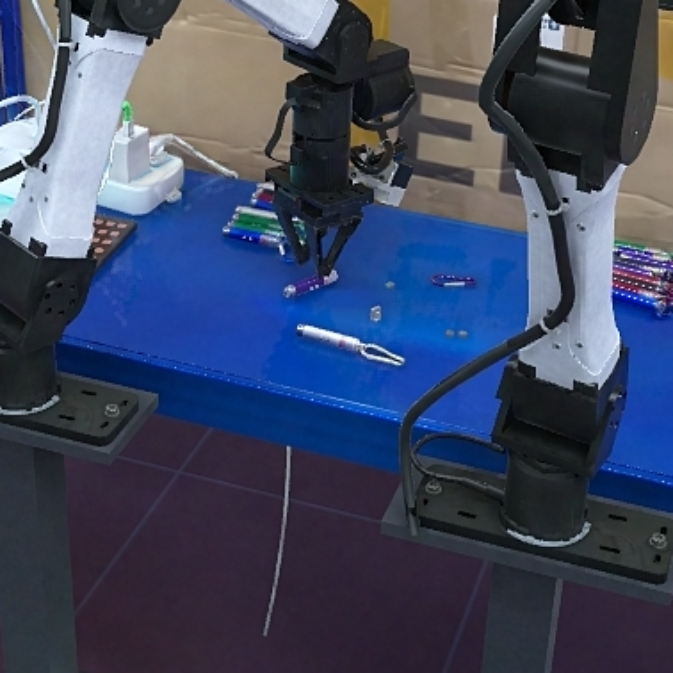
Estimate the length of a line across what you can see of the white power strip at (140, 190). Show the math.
Actual size ~ 10.4 cm
Opposite edges: (103, 206), (184, 173)
Apparent size = sqrt((184 - 103)**2 + (206 - 173)**2) = 87 px
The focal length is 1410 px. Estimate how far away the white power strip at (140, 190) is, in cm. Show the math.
Distance = focal length * actual size / apparent size = 1410 * 10.4 / 87 = 168.6 cm
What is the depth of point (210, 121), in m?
1.664
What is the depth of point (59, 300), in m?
1.165
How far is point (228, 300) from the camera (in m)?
1.420
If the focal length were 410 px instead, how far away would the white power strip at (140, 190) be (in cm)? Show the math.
Distance = focal length * actual size / apparent size = 410 * 10.4 / 87 = 49.0 cm
